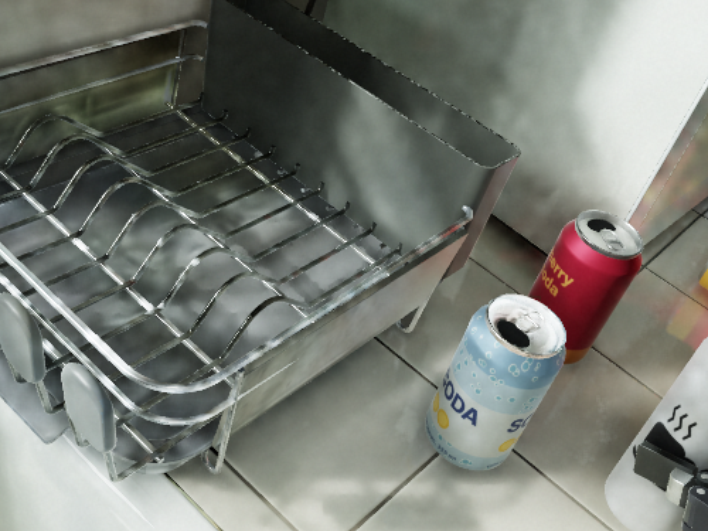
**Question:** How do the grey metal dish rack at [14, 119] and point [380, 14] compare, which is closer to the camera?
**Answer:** The grey metal dish rack at [14, 119].

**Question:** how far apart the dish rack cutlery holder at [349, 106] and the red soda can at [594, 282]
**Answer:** ~23.2 centimetres.

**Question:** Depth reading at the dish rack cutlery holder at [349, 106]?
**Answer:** ~68.4 centimetres.

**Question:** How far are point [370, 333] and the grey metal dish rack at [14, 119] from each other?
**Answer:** ~31.3 centimetres.

